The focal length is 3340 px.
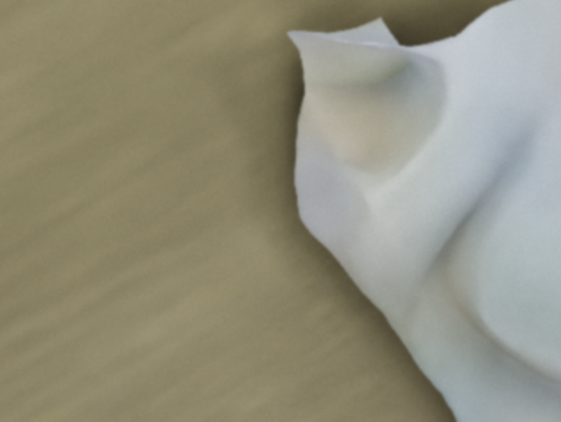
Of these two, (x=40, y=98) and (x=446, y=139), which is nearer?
(x=446, y=139)

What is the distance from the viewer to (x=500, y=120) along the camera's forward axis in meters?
0.535

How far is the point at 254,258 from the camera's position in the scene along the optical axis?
0.562 meters

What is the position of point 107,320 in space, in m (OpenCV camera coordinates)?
(-0.029, 0.018, 0.562)

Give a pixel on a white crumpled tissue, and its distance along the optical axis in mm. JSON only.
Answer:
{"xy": [489, 183], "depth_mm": 539}

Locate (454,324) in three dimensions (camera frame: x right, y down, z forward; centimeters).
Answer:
(2.8, 1.8, 53.8)

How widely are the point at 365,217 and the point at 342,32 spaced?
0.098 ft

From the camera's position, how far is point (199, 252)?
563 mm

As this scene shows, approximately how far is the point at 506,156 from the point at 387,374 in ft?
0.146

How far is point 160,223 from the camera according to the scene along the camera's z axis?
565 mm

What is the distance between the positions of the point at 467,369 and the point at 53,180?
0.266 feet

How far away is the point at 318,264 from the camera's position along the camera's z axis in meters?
0.561

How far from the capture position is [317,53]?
53.7cm

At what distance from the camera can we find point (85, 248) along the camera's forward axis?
565mm

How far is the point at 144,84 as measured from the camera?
0.570m

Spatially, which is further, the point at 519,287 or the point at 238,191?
the point at 238,191

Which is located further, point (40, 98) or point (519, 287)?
point (40, 98)

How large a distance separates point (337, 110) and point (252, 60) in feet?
0.100
